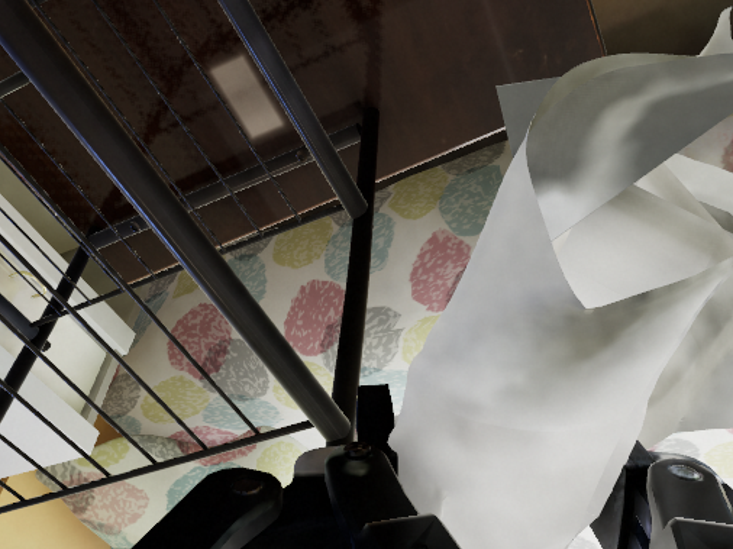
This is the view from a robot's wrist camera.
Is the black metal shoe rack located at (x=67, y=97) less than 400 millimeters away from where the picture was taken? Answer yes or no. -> yes
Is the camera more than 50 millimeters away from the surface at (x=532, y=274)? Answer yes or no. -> yes
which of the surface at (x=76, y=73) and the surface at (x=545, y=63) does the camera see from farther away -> the surface at (x=545, y=63)
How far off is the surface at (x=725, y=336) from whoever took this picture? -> 145 millimeters
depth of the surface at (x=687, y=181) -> 147 millimeters
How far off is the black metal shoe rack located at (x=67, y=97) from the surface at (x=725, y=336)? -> 195 millimeters
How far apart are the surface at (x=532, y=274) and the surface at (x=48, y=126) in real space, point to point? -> 597 millimeters
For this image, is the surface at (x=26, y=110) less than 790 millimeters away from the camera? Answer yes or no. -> yes
